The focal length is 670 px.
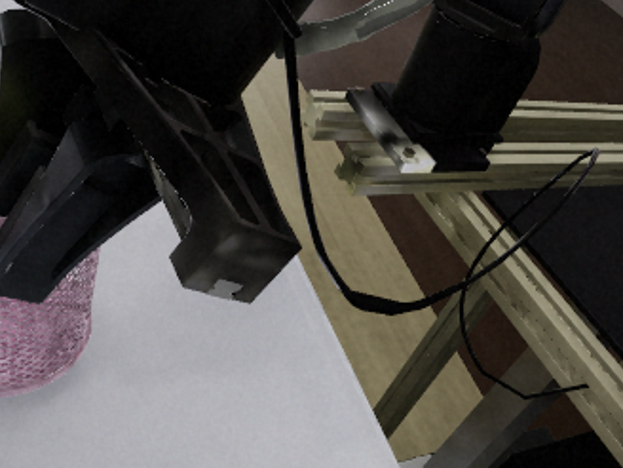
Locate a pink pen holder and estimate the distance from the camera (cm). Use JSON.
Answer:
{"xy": [2, 379], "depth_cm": 25.1}

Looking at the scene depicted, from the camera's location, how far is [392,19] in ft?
0.606

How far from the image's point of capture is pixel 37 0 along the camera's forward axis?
14.2 centimetres

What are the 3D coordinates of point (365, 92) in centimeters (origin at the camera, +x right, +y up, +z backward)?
(4.3, 11.9, -58.3)

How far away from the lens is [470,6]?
0.499m

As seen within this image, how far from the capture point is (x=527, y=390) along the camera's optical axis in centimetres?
67.3

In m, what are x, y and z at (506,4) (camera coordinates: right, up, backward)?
(0.132, 0.157, -0.486)

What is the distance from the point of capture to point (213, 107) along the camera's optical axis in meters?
0.175

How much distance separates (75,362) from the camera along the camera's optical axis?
27.6cm

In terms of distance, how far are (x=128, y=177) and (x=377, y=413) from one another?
780 mm

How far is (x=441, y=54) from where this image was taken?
20.23 inches

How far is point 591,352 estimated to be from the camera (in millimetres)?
495
